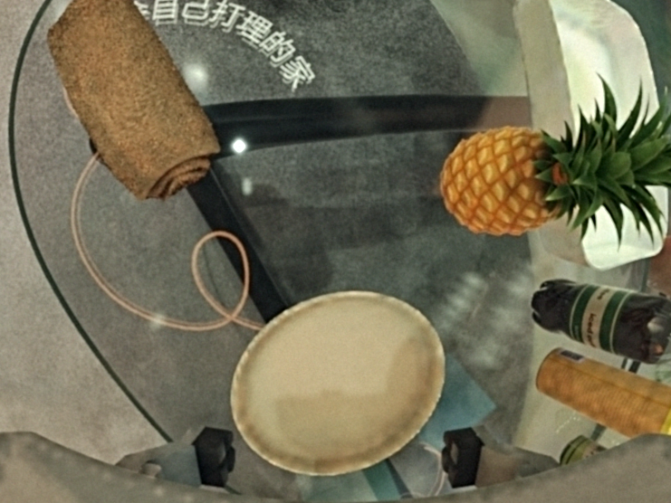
Operator: What's the approach distance from the fingertips to the dark bottle at (559,303)? Roughly is fine.
Robot: 8 inches.
Operator: I need to center on the brown cloth at (137,149). Shift left or right?
Robot: Left.
Operator: Do I correct left or right to get aligned with the dark bottle at (559,303)?
Robot: Right.
Operator: So is the beige round plate at (323,362) left of the fingers, or right of them?
Robot: Left.
Operator: Looking at the image, is the orange chips can at (607,383) situated on the gripper's left or right?
Robot: Right.
Operator: gap between jaw tips and point (53,33)? Roughly is fine.
Robot: 14 inches.
Operator: In the image from the wrist camera, what shift lines the gripper up on point (82,118)? Roughly is fine.
Robot: Left: 8 inches / up: 6 inches.
Operator: Left or right: which way must the jaws travel to line up with the pineapple at (621,168)?
Robot: Right.
